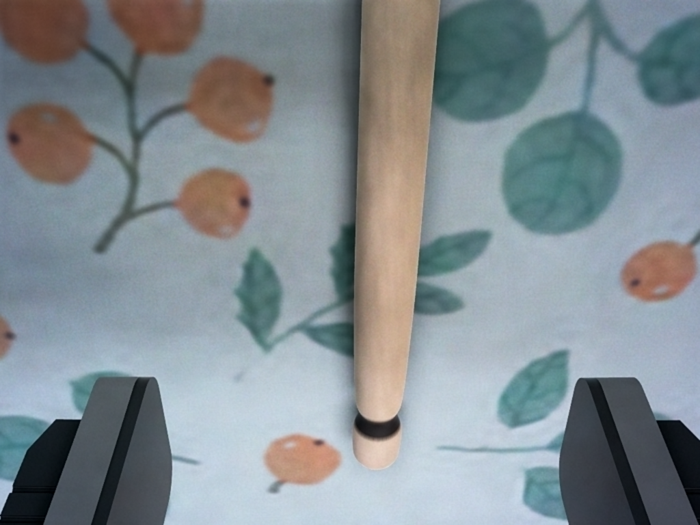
Measured from the camera, the wooden dowel @ 391,230 is 204 millimetres away.
The spot at 254,154 sits 210 millimetres from the camera.
In camera coordinates, the spot at 145,72 has a depth of 196 millimetres.
The spot at 291,126 sits 205 millimetres from the camera.
